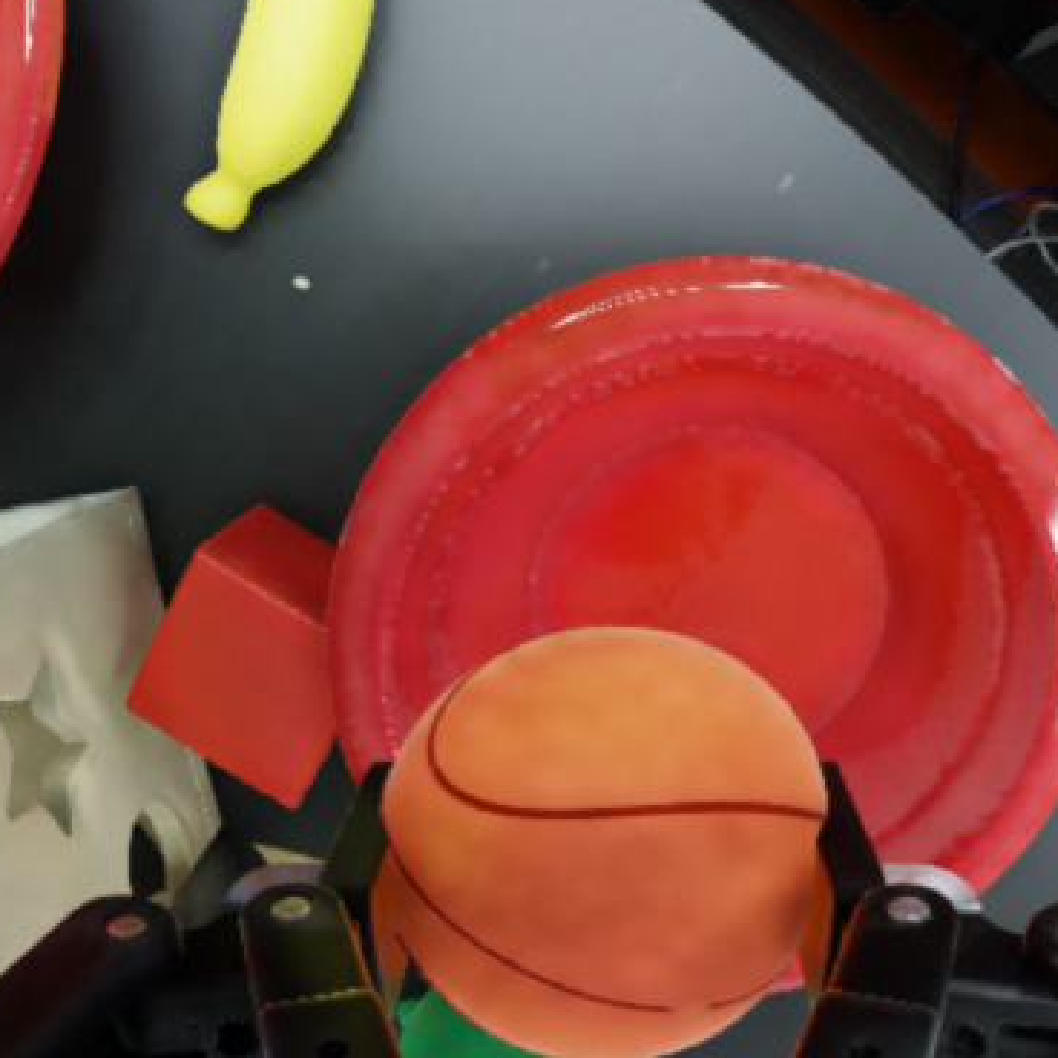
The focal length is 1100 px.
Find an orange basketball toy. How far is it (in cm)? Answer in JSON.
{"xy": [619, 800], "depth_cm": 12.0}
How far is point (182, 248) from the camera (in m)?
0.26
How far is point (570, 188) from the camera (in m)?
0.26
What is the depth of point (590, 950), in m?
0.12
